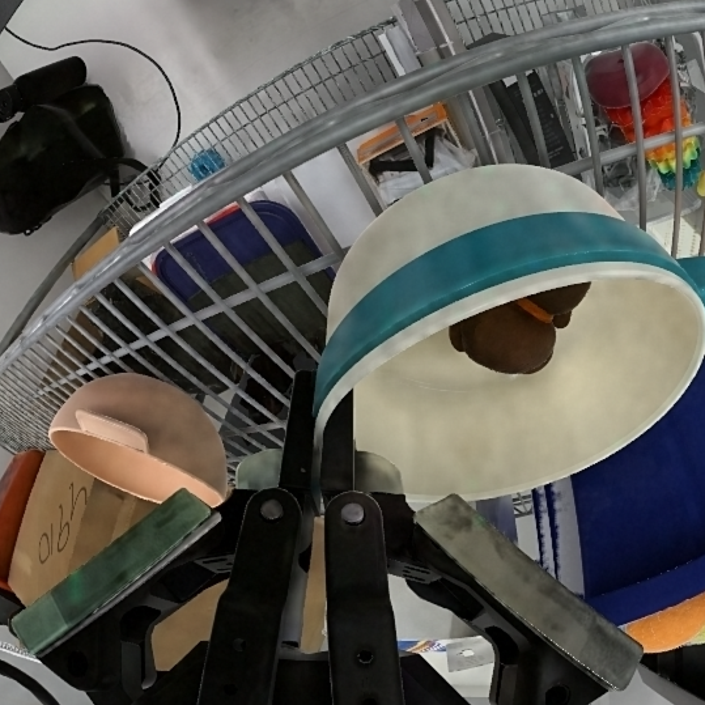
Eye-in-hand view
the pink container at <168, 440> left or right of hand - Left.
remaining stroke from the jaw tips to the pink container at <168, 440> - 0.6 inches.
